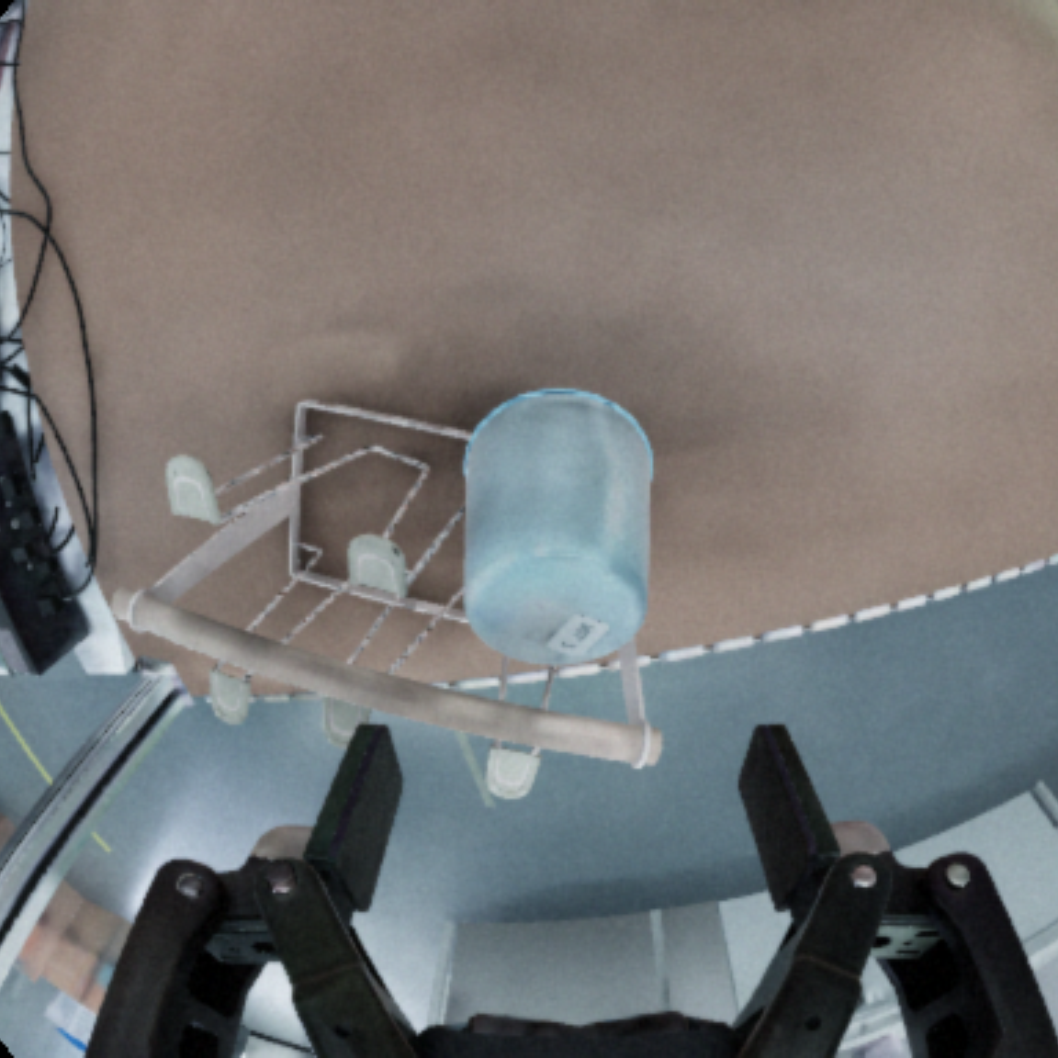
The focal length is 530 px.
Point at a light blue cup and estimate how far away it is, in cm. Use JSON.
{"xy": [593, 557], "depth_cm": 17.1}
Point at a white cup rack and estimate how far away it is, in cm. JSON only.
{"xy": [428, 703], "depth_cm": 18.0}
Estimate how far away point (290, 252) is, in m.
0.27
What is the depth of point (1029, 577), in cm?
115.8
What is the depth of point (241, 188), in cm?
25.4
